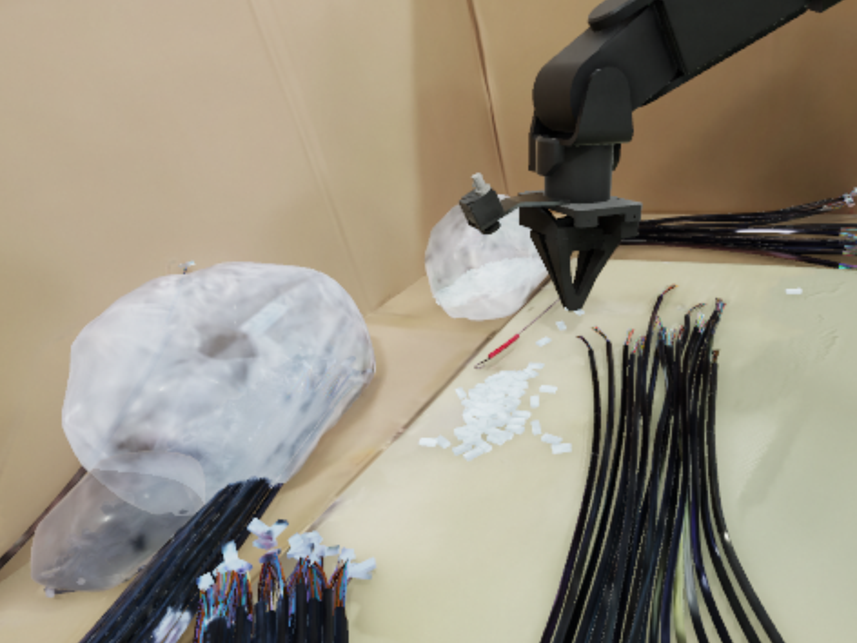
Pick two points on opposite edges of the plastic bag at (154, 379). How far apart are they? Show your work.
Physical size ≈ 14.6 cm
Edges: (110, 307), (222, 488)
Size in the image = √((222 − 110)² + (488 − 307)²) = 213 px
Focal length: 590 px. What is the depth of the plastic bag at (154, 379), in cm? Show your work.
Depth = focal length × physical size / size in the image = 590 × 14.6 / 213 = 40.4 cm
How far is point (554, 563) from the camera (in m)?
0.34
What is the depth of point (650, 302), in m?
0.62
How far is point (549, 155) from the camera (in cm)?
47.1
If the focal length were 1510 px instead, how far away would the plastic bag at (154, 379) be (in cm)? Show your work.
Depth = focal length × physical size / size in the image = 1510 × 14.6 / 213 = 103.5 cm
